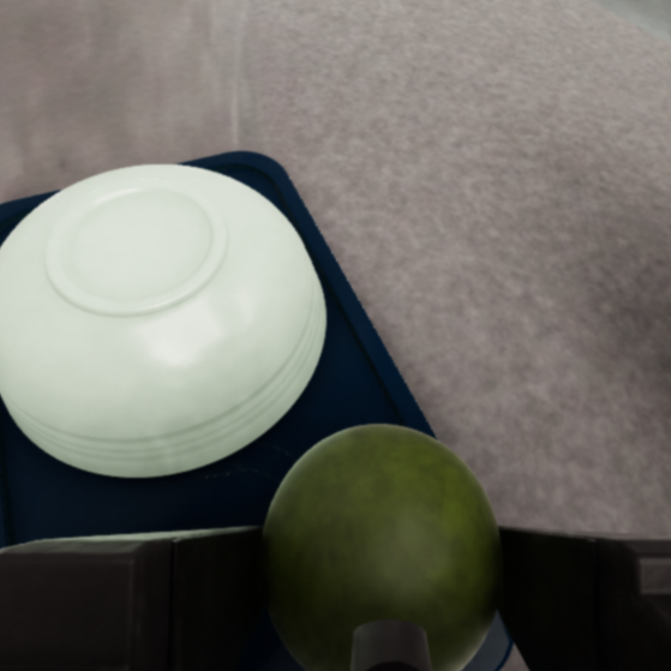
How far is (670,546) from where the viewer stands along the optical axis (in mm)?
78

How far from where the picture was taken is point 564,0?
1.341 ft

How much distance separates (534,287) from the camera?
25.2cm

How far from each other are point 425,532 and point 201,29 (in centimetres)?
37.8

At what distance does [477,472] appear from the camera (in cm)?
20.6

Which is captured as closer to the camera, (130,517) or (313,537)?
(313,537)

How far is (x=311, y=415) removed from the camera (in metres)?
0.20

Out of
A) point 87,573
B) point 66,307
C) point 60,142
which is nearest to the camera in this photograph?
point 87,573

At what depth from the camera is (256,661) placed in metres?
0.17

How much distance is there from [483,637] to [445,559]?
0.03 m

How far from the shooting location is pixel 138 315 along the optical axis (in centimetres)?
15.7

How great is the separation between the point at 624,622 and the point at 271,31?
400 mm

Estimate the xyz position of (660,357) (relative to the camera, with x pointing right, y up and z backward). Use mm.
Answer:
(172, -11, -237)

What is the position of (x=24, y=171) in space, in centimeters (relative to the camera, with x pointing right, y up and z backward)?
(-17.1, 9.2, -26.5)

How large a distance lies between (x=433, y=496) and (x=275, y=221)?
0.12 m

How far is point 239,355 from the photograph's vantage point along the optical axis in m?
0.17

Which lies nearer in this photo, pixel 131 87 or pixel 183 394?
pixel 183 394

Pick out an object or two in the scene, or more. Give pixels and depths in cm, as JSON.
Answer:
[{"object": "pale green bowl", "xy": [108, 289], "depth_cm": 16.1}]
